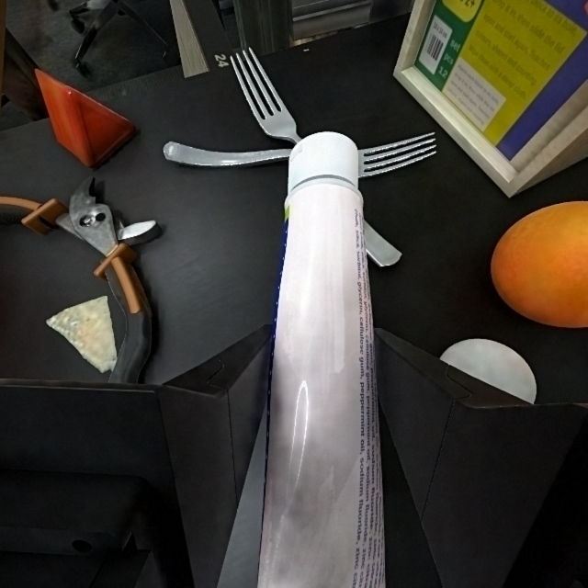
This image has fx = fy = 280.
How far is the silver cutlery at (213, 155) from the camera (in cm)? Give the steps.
Physical size ≈ 8.7 cm
Edges: (163, 153), (284, 160)
Size in pixels = √((284 - 163)² + (160 - 153)²) = 121 px
Distance from the camera = focal length · physical size / size in pixels = 280 · 8.7 / 121 = 20.1 cm
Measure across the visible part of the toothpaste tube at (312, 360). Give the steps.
Physical size ≈ 3.4 cm
Edges: (270, 360), (374, 360)
Size in pixels = 374 - 270 = 104 px
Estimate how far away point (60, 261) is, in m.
0.18
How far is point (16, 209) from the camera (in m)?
0.18
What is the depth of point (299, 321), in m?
0.08
